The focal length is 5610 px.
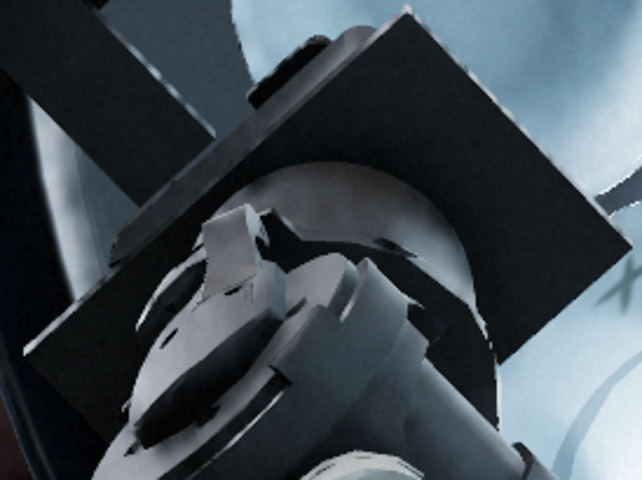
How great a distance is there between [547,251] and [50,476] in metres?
0.138

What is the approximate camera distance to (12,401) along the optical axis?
1175 millimetres

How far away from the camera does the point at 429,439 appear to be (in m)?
0.959

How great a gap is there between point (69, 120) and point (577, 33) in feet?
0.751

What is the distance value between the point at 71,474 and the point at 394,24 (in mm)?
147

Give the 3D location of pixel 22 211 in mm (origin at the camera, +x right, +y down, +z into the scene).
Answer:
(-63, -6, 1177)

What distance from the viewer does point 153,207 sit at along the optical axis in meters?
1.116

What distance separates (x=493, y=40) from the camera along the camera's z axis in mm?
1270

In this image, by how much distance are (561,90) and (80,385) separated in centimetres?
20.5

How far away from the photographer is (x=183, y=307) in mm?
1021

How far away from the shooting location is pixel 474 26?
127.0cm

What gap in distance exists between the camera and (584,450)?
1.257m

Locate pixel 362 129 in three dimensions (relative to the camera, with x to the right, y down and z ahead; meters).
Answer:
(0.008, -0.021, 1.084)

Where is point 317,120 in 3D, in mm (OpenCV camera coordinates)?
(-1, -23, 1084)

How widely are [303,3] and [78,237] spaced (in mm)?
79

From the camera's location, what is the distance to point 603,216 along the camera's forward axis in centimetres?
109.0

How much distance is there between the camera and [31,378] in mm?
1175
